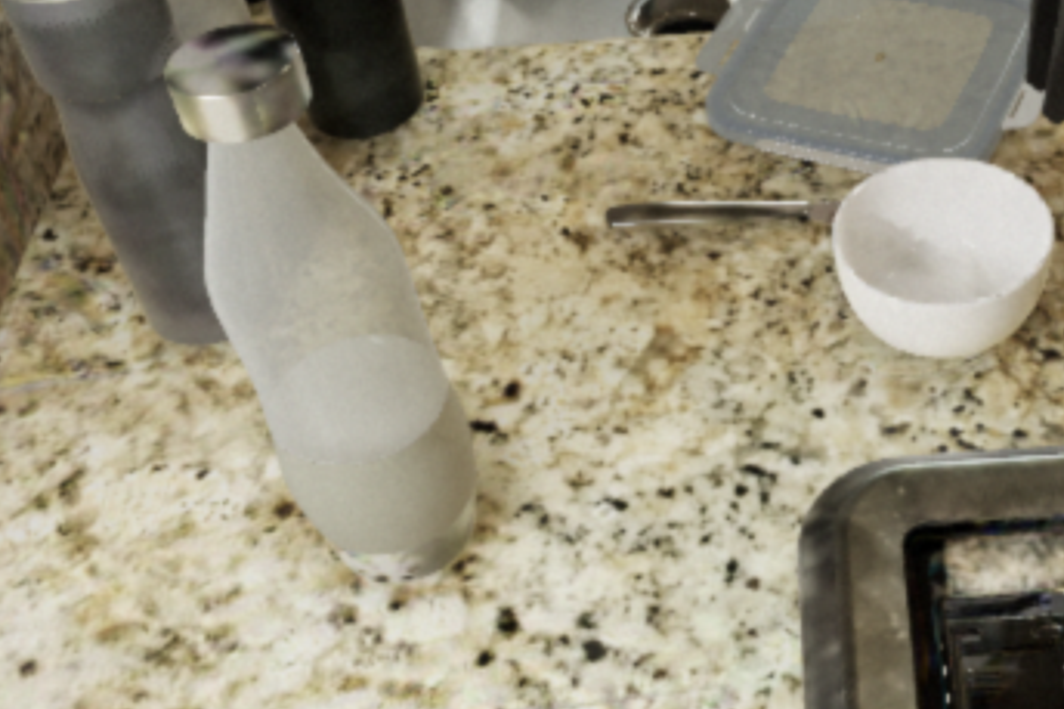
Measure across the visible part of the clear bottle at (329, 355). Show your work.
True span ≈ 7.2 cm
Edges: (254, 384), (425, 319)
Apparent span = √((425 − 254)² + (384 − 319)²) = 183 px
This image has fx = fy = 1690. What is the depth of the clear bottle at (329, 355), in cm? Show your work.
Distance from the camera = focal length × true span / apparent span = 1690 × 7.2 / 183 = 66.5 cm
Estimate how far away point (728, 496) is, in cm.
78.9
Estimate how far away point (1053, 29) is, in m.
0.833
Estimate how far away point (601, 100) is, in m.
1.006
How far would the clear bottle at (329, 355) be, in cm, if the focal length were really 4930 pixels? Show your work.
Distance from the camera = focal length × true span / apparent span = 4930 × 7.2 / 183 = 194.0 cm
